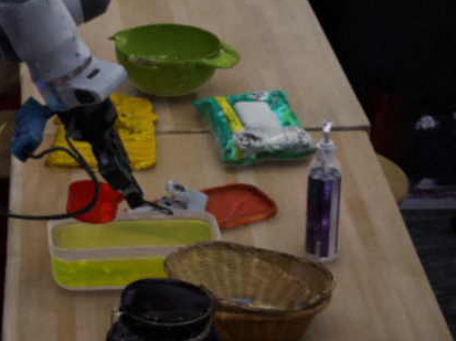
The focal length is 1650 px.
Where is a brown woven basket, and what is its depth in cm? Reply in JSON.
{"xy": [205, 267], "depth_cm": 224.6}
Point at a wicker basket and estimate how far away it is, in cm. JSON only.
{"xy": [267, 324], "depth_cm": 212.2}
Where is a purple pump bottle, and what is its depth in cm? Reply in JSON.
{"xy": [318, 241], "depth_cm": 235.9}
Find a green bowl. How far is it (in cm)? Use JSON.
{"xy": [198, 59], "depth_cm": 285.8}
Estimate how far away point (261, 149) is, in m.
2.67
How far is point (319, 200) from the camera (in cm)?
233.3
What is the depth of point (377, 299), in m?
2.28
